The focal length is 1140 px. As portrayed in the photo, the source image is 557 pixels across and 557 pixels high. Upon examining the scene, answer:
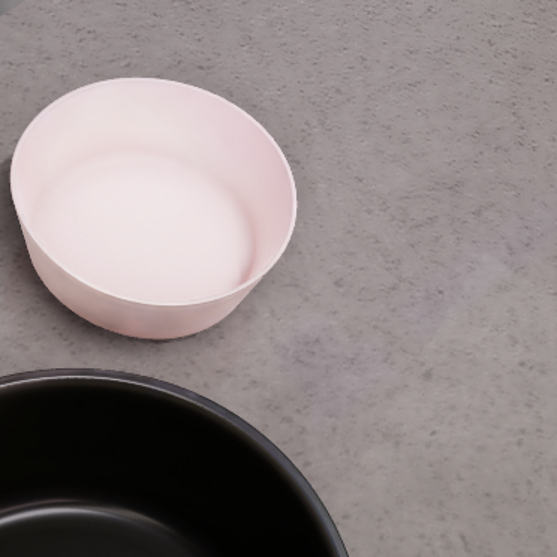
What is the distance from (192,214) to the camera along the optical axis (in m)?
0.52

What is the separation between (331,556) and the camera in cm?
35.9

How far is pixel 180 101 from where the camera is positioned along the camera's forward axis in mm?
511

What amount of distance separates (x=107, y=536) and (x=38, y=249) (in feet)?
0.37

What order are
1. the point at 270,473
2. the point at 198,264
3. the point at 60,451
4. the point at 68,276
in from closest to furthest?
the point at 270,473, the point at 60,451, the point at 68,276, the point at 198,264

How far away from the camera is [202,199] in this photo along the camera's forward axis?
0.53 metres

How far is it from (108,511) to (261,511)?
73 millimetres

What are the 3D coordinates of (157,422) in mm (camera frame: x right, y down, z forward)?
(-41, 49, 389)

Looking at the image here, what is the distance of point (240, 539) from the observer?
41.4 centimetres

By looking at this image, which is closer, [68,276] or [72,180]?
[68,276]

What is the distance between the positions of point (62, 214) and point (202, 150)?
71 millimetres

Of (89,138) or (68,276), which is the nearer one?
(68,276)

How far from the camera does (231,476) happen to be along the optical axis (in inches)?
15.51

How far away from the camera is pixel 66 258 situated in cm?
49.3

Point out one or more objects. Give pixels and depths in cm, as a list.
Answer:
- pink bowl (151, 243): 50.7 cm

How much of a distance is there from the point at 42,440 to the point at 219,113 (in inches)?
7.10

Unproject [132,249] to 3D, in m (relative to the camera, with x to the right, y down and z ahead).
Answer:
(-0.064, -0.013, 0.503)

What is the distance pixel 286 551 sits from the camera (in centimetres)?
38.9
